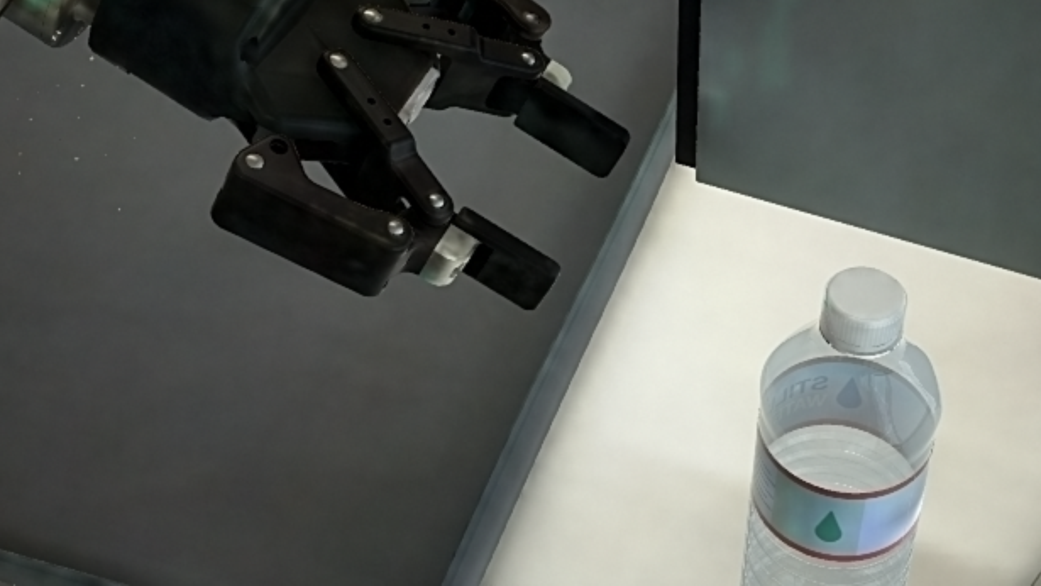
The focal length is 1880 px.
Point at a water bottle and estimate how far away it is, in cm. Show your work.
Pixel: (852, 447)
Endpoints: (756, 427), (933, 444)
Size in the image = √((933 − 756)² + (444 − 427)²) = 178 px
Physical size ≈ 6.0 cm
Distance from the camera = focal length × physical size / size in the image = 1880 × 6.0 / 178 = 63.4 cm
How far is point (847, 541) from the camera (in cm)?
64.3
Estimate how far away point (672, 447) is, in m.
0.809
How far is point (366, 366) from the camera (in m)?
0.836
